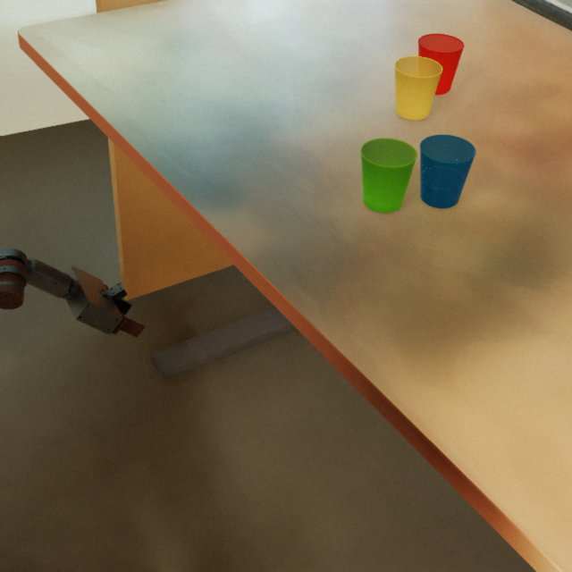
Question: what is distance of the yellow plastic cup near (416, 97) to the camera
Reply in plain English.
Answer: From the viewpoint of this photo, the yellow plastic cup near (416, 97) is 4.7 feet away.

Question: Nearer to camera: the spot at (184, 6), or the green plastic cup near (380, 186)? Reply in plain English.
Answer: Weighing the spot at (184, 6) against the green plastic cup near (380, 186) for camera distance, the nearer is the green plastic cup near (380, 186).

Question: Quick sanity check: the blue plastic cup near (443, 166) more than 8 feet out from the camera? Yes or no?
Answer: no

